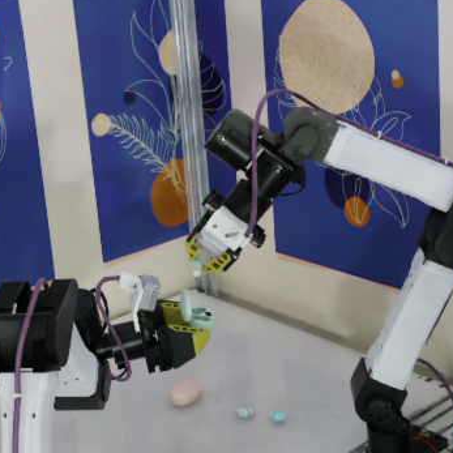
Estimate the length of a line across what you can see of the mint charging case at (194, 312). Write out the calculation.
True size ≈ 6.3 cm
Opposite edges: (180, 300), (212, 328)
Size in the image = √((212 - 180)² + (328 - 300)²) = 43 px
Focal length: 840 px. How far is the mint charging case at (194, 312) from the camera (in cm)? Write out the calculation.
Distance = focal length · true size / size in the image = 840 · 6.3 / 43 = 123.1 cm
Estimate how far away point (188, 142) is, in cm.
194.0
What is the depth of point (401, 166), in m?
1.13
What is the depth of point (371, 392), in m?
1.20
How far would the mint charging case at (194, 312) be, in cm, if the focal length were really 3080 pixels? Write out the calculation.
Distance = focal length · true size / size in the image = 3080 · 6.3 / 43 = 451.3 cm
